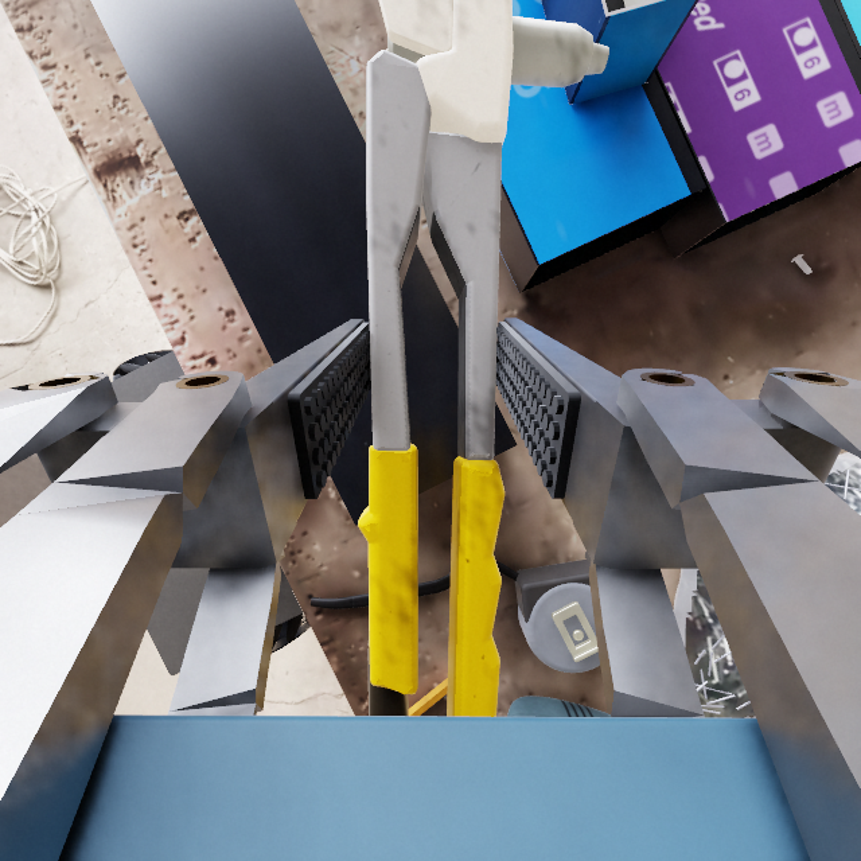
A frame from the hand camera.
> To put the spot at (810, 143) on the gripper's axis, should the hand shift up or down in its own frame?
Up
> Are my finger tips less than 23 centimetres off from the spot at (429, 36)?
Yes
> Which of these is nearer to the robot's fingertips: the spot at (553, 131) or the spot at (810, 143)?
The spot at (553, 131)
